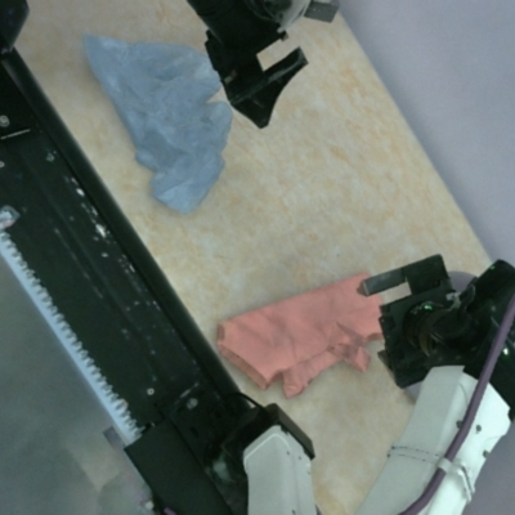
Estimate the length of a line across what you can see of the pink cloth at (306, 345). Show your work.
True span ≈ 13.3 cm
Edges: (290, 297), (317, 375)
Apparent span = √((317 - 290)² + (375 - 297)²) = 83 px
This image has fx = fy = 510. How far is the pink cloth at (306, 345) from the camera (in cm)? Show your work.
Depth = focal length × true span / apparent span = 510 × 13.3 / 83 = 81.7 cm
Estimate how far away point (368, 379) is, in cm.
89.7
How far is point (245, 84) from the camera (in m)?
0.575
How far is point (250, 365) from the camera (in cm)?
75.3
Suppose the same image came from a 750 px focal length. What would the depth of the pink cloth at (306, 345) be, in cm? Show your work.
Depth = focal length × true span / apparent span = 750 × 13.3 / 83 = 120.2 cm
